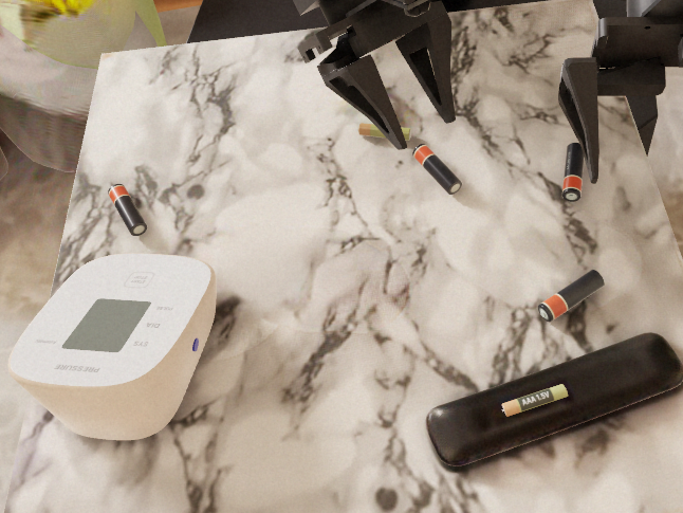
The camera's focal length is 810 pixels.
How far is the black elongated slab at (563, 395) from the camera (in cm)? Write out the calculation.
Real size ≈ 16.8 cm
Edges: (431, 442), (677, 355)
Apparent size = √((677 - 431)² + (442 - 355)²) = 261 px
Distance = focal length · real size / apparent size = 810 · 16.8 / 261 = 52.1 cm
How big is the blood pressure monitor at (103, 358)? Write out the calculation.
Real size ≈ 13.2 cm
Edges: (74, 431), (147, 253)
Apparent size = √((147 - 74)² + (431 - 253)²) = 192 px
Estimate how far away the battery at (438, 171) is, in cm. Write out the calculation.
Real size ≈ 5.1 cm
Edges: (415, 147), (458, 191)
Apparent size = √((458 - 415)² + (191 - 147)²) = 62 px
Distance = focal length · real size / apparent size = 810 · 5.1 / 62 = 66.6 cm
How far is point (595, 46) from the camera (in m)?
0.553
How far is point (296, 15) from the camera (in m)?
1.100
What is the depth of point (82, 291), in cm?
55.5
